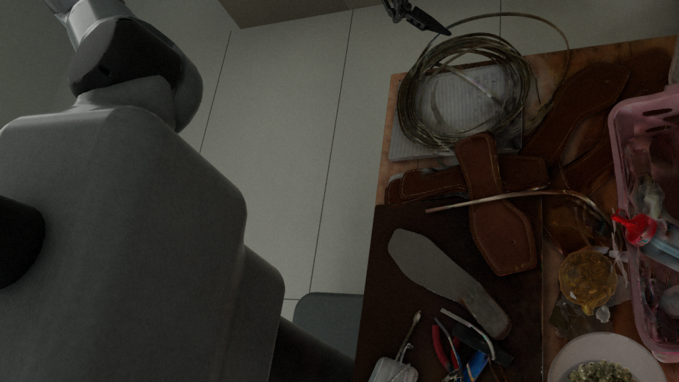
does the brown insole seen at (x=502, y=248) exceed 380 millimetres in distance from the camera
Yes.
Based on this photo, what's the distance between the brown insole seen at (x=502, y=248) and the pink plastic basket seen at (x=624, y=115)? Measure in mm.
257 millimetres.
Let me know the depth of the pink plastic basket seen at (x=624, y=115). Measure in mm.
823 millimetres.
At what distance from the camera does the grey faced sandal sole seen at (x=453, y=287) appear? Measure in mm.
880 millimetres.
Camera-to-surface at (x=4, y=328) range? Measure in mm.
441 millimetres.
